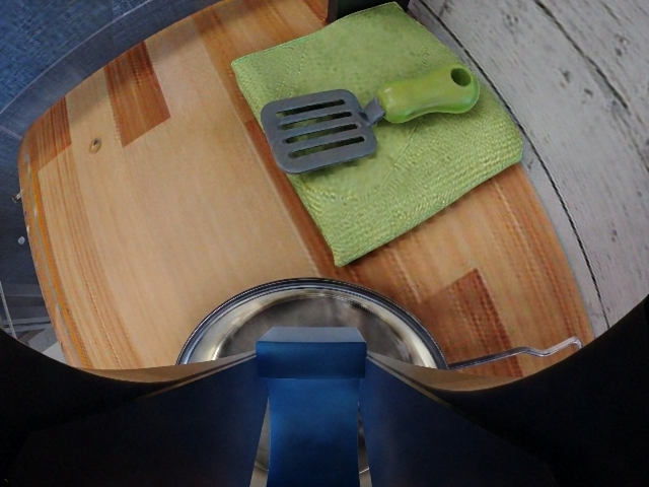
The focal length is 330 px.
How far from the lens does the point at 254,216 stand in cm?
13.4

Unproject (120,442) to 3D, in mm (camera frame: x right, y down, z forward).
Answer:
(-21, 20, 24)

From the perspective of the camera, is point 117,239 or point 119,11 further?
point 119,11

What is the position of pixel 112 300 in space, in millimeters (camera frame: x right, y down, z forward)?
(-100, 27, 129)

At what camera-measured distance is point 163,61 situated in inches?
5.69

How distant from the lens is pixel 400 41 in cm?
13.4

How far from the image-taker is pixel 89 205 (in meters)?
0.135

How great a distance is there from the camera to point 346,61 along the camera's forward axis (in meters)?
0.135

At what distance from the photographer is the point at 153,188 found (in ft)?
0.445

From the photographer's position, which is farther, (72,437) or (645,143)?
(645,143)

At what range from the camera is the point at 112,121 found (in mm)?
140

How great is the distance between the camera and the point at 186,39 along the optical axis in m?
0.146

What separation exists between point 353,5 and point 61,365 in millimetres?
174

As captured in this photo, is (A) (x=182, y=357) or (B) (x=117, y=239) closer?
(A) (x=182, y=357)

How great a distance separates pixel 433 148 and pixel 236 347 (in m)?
0.117

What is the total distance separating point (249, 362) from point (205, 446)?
0.100ft

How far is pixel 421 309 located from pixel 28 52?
30.4 cm
